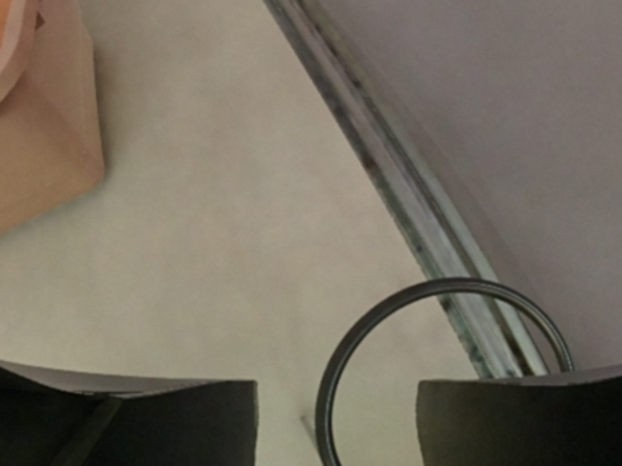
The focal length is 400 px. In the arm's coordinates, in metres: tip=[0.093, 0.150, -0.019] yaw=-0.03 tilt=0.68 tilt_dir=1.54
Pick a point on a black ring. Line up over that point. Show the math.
Black ring: at (316, 436)
Where the gripper would land: (335, 369)
Error right in the picture ≈ -0.005 m
Error up in the picture ≈ -0.020 m
Picture right, in the arm's axes = (cos(yaw), sin(yaw)) = (cos(-0.03), sin(-0.03)) = (1.000, -0.030)
Picture up, in the arm's axes = (-sin(yaw), cos(yaw)) = (0.030, 1.000)
Move = error right · picture right + error up · picture up = -0.005 · (1.000, -0.030) + (-0.020) · (0.030, 1.000) = (-0.006, -0.020) m
Target = tip + move = (0.093, 0.150) + (-0.006, -0.020) = (0.087, 0.130) m
Length of the move = √((-0.006)² + (-0.020)²) = 0.021 m
Lined up before moving (within 0.02 m)? 0.021 ≥ 0.02, so no
